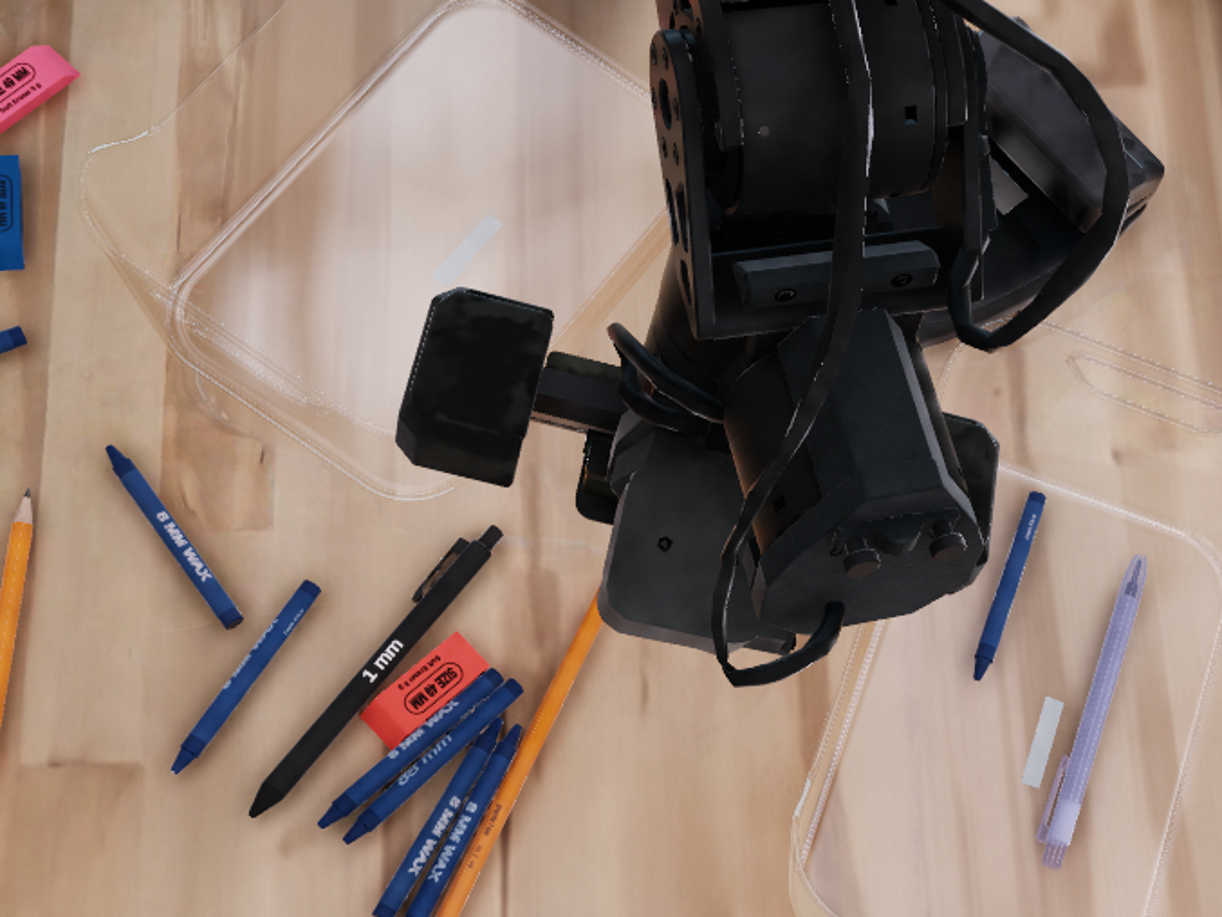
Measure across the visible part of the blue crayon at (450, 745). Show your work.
True size ~ 8.8 cm
Opposite edges: (345, 842), (518, 683)
Size in the image = sqrt((518 - 345)**2 + (842 - 683)**2) = 235 px
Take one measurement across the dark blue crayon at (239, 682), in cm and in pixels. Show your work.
True size ~ 8.9 cm
Opposite edges: (173, 772), (315, 583)
Size in the image = sqrt((315 - 173)**2 + (772 - 583)**2) = 236 px
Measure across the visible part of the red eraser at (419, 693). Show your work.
True size ~ 5.0 cm
Opposite edges: (373, 732), (473, 648)
Size in the image = sqrt((473 - 373)**2 + (732 - 648)**2) = 131 px
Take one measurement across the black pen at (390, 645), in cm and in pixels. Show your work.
True size ~ 14.5 cm
Opposite edges: (249, 811), (494, 525)
Size in the image = sqrt((494 - 249)**2 + (811 - 525)**2) = 377 px
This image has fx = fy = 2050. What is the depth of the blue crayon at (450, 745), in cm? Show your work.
Depth = focal length * true size / size in the image = 2050 * 8.8 / 235 = 76.8 cm
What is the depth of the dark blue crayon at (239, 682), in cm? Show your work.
Depth = focal length * true size / size in the image = 2050 * 8.9 / 236 = 77.3 cm
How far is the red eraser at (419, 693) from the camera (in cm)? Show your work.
Depth = focal length * true size / size in the image = 2050 * 5.0 / 131 = 78.2 cm
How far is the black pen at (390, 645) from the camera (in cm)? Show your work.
Depth = focal length * true size / size in the image = 2050 * 14.5 / 377 = 78.8 cm
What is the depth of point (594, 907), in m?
0.784
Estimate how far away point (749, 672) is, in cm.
50.1
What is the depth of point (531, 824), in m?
0.790
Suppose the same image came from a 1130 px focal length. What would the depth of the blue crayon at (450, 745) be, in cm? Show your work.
Depth = focal length * true size / size in the image = 1130 * 8.8 / 235 = 42.3 cm
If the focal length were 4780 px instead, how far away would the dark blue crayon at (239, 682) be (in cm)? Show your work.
Depth = focal length * true size / size in the image = 4780 * 8.9 / 236 = 180.3 cm
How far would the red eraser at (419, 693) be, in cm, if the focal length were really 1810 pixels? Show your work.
Depth = focal length * true size / size in the image = 1810 * 5.0 / 131 = 69.1 cm
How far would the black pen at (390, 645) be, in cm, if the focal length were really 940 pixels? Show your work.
Depth = focal length * true size / size in the image = 940 * 14.5 / 377 = 36.2 cm
